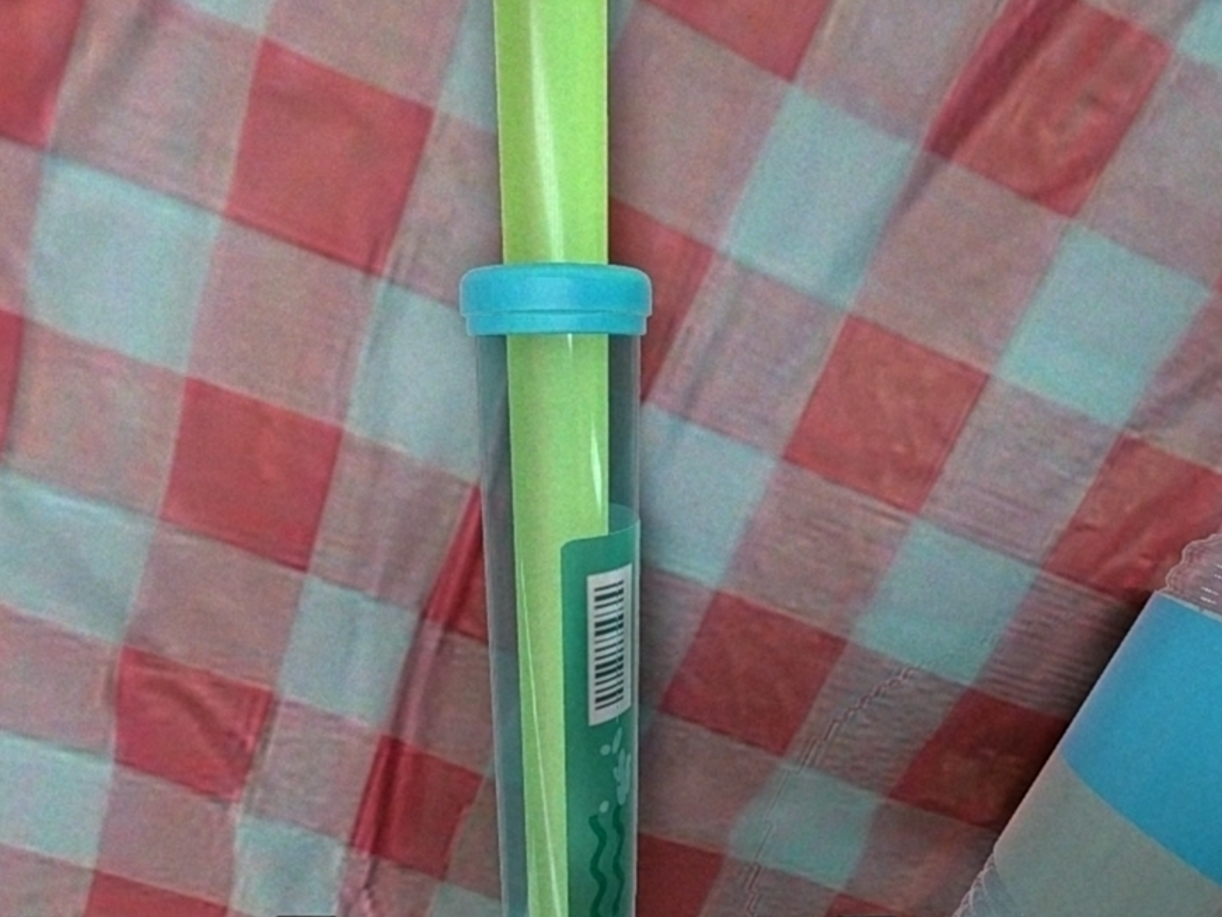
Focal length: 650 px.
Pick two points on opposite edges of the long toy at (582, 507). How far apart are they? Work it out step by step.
Real size ≈ 2.7 cm
Edge pixels: (482, 507), (639, 507)
Apparent size = 639 - 482 = 157 px
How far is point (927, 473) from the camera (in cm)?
13.5
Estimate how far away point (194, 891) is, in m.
0.16
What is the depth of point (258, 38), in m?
0.12
